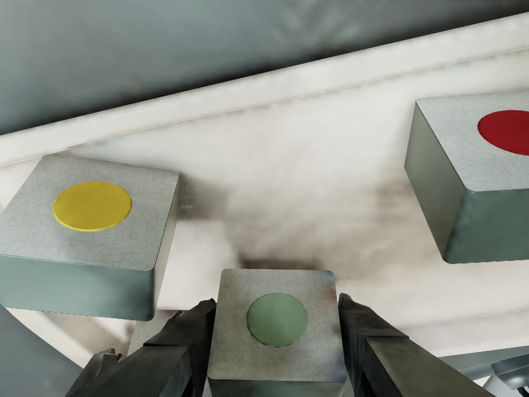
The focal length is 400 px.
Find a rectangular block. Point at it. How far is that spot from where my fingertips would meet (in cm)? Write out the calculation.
Where the fingertips would meet: at (276, 302), depth: about 13.3 cm
Rectangular block: at (60, 221), depth: about 9.4 cm
Ahead = object depth - fingertip depth = 9.4 - 13.3 = -3.9 cm
Right of the fingertips: about -5.2 cm
Down from the fingertips: about -2.9 cm
Straight-line distance = sqrt(ahead^2 + right^2 + down^2) = sqrt((-3.9)^2 + (-5.2)^2 + (-2.9)^2) = 7.1 cm
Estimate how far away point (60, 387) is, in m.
0.220
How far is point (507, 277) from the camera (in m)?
0.151
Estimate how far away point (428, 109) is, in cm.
9.6
